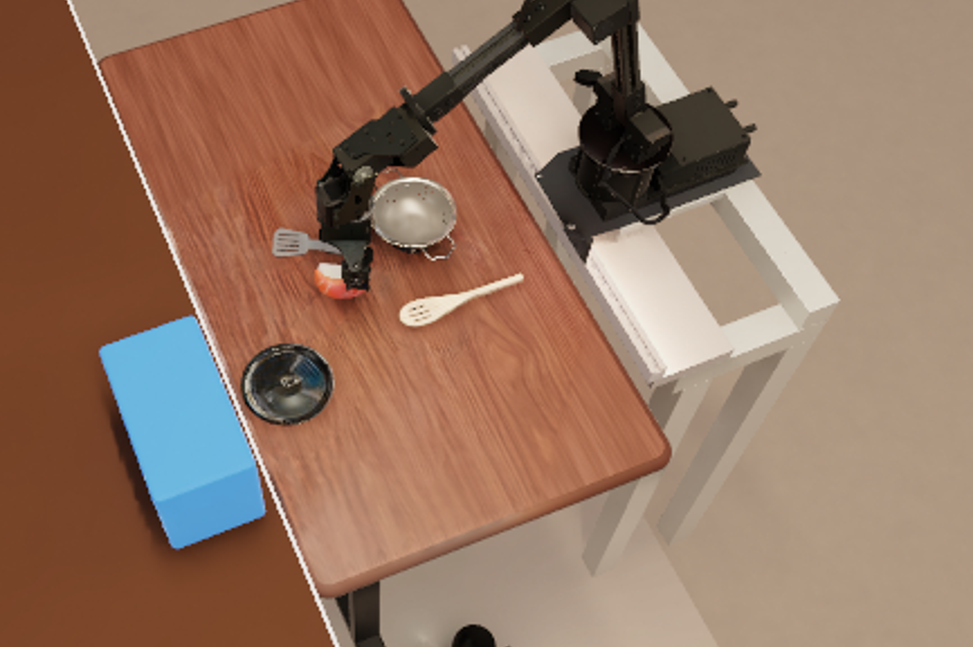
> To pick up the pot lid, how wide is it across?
10 centimeters
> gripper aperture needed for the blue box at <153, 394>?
9 centimeters
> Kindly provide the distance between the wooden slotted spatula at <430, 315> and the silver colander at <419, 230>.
11 centimeters
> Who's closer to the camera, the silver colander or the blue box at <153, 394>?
the blue box
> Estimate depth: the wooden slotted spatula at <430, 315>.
130 centimeters
